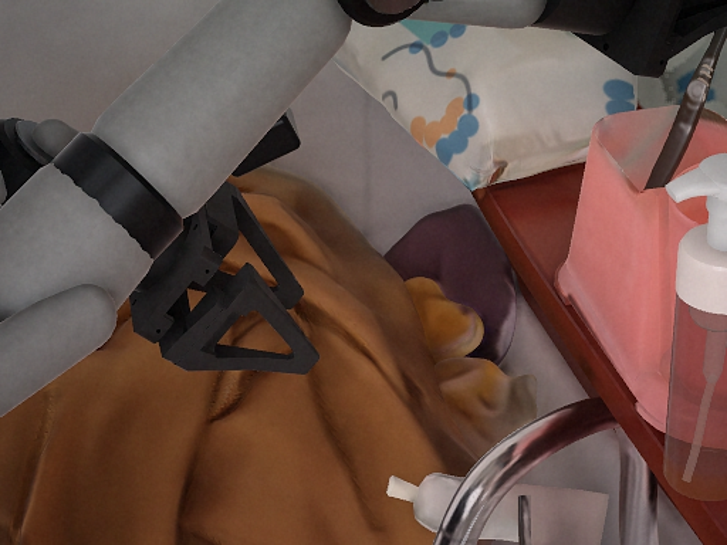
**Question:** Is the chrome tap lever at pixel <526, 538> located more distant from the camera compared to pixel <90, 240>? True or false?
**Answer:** True

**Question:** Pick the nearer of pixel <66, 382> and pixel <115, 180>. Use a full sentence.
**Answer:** Of pixel <66, 382> and pixel <115, 180>, nearest the camera position is pixel <115, 180>.

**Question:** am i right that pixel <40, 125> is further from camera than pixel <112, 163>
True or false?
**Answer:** True

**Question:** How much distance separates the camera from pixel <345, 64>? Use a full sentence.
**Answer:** The camera is separated from pixel <345, 64> by 5.1 ft.

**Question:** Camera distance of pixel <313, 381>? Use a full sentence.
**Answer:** The z-distance from the camera to pixel <313, 381> is 5.0 ft.

